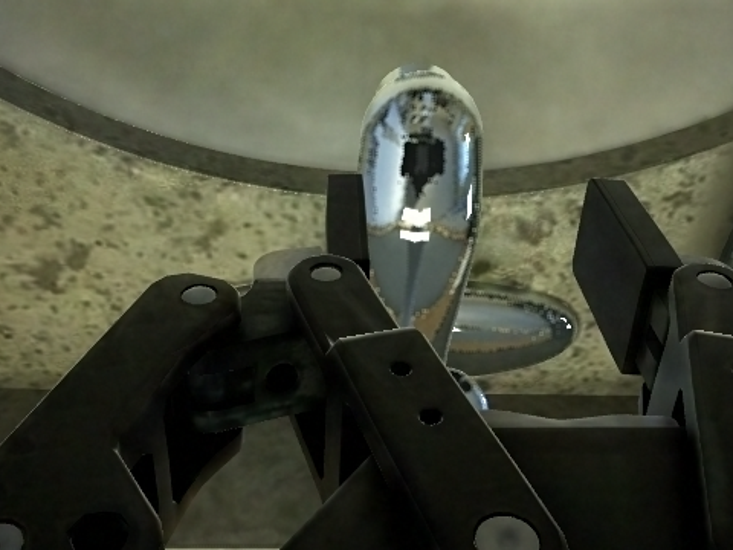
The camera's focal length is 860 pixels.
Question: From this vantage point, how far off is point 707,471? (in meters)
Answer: approx. 0.089 m

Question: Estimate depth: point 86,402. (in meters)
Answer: approx. 0.099 m

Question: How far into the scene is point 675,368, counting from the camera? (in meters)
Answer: approx. 0.116 m

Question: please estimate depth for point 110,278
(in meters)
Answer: approx. 0.327 m

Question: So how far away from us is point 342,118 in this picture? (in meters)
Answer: approx. 0.338 m

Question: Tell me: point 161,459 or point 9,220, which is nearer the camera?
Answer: point 161,459

